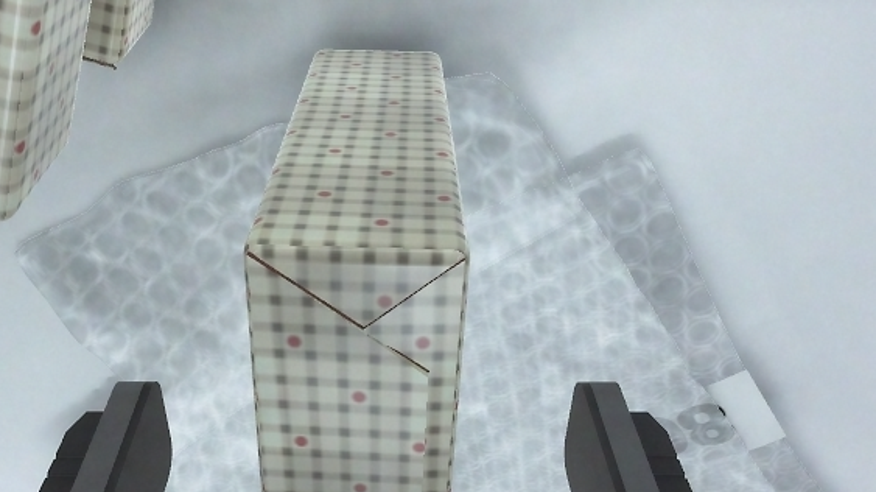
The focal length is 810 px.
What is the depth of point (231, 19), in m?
0.196
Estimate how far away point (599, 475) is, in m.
0.131
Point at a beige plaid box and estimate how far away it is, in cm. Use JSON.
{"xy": [347, 393], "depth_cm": 11.8}
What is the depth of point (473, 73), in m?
0.204
